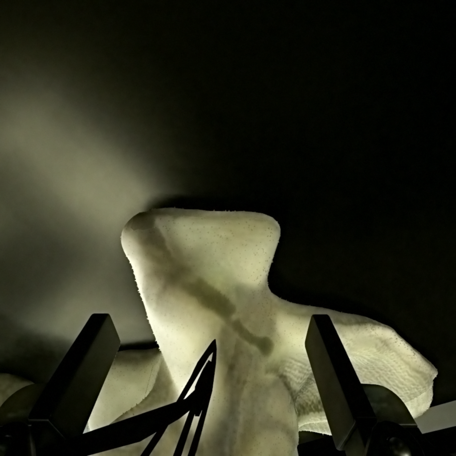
In the photo, does point (x=164, y=119) appear to the left of the hand? (Y/N)
Y

Is point (x=421, y=128) still farther away than 3 inches along the line the tool tip is pointing? (Y/N)
N

What's the sideways correction so the jaws line up with point (x=421, y=128)? I need it in inches.
3.8 right

Robot, how far are your fingertips from point (x=57, y=16)? I need it in inches. Just the number.
5.2

